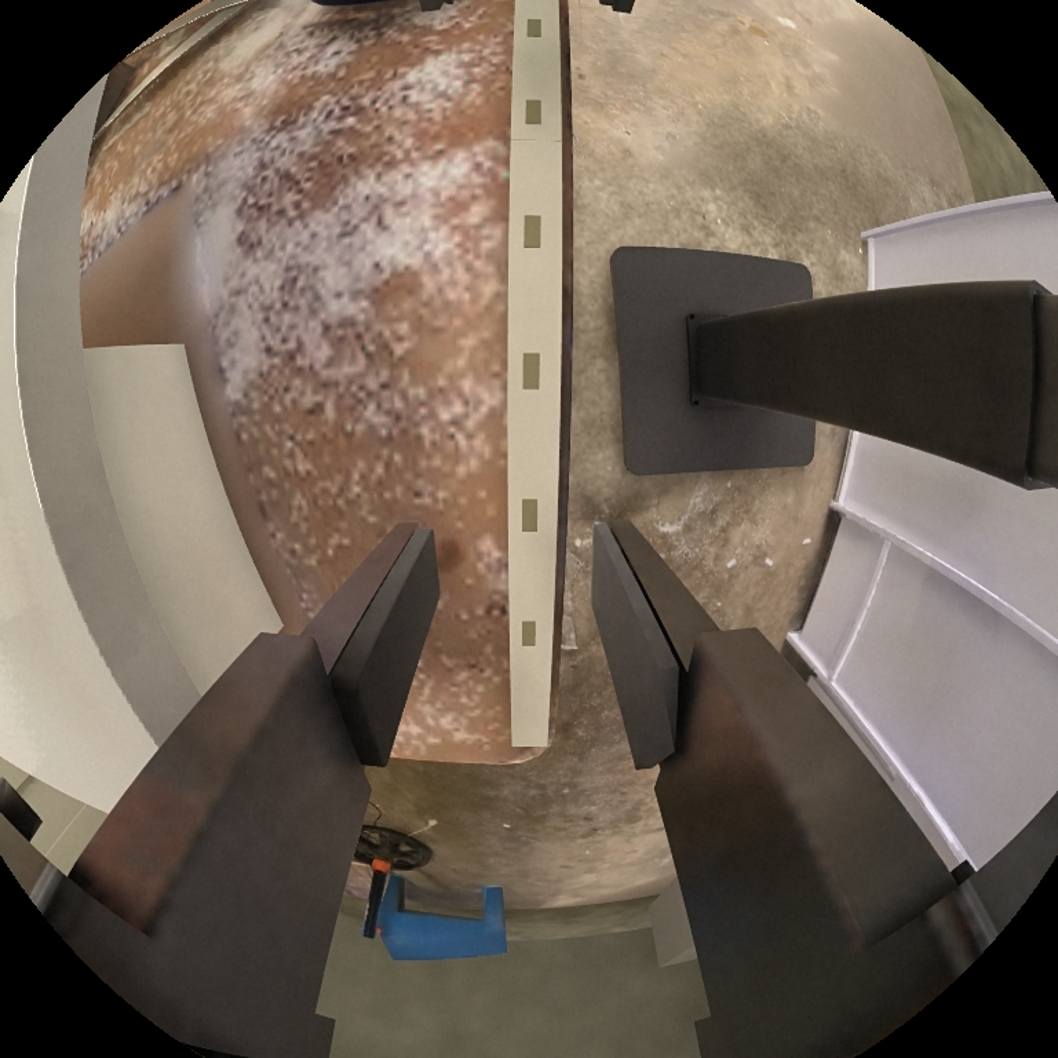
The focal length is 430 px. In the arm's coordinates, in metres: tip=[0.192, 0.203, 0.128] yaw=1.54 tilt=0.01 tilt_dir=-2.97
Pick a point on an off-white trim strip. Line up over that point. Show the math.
Off-white trim strip: at (533, 204)
Going straight down, the gripper lands at: (516, 506)
Error right in the image ≈ 0.006 m
Error up in the image ≈ 0.078 m
Image right, in the arm's axes = (cos(yaw), sin(yaw)) = (cos(1.54), sin(1.54)) = (0.031, 1.000)
Image up, in the arm's axes = (-sin(yaw), cos(yaw)) = (-1.000, 0.031)
Move = error right × image right + error up × image up = 0.006 × (0.031, 1.000) + 0.078 × (-1.000, 0.031) = (-0.078, 0.008) m
New position = tip + move = (0.192, 0.203) + (-0.078, 0.008) = (0.114, 0.211) m
Length of the move = √((-0.078)² + 0.008²) = 0.078 m
Lined up already (within 0.02 m)? 0.078 ≥ 0.02, so no
